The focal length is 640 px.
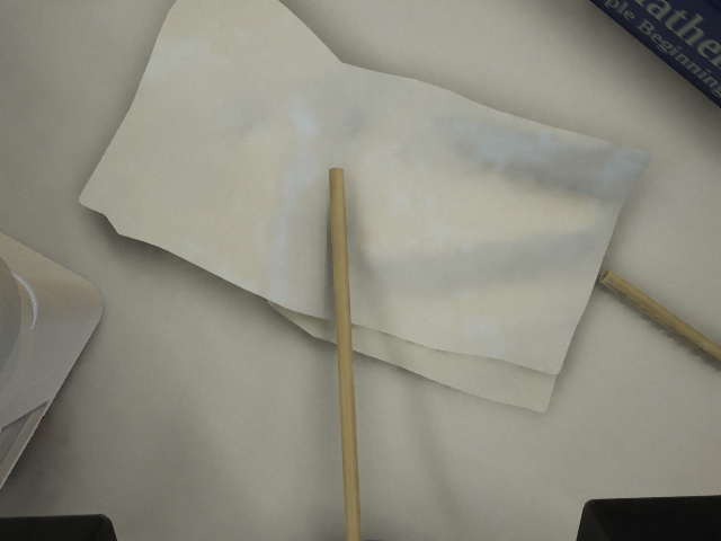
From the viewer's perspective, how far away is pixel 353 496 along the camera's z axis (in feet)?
0.654

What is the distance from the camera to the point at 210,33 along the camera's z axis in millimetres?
219

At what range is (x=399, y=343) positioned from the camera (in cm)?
23.4

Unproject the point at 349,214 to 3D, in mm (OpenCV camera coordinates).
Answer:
(-4, -20, 232)

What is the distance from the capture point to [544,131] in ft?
0.692

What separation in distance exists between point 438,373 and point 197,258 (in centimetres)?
9.5

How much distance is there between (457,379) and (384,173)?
8.0 cm

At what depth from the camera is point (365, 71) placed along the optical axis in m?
0.220

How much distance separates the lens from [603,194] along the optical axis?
0.223 m

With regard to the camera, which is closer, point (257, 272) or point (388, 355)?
point (257, 272)

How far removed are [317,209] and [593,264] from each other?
0.102 meters

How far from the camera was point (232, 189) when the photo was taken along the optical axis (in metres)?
0.220

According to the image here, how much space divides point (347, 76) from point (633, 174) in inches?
3.98

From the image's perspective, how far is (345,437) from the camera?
8.03 inches

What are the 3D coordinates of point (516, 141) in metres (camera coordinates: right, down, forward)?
(0.052, -0.043, 0.217)
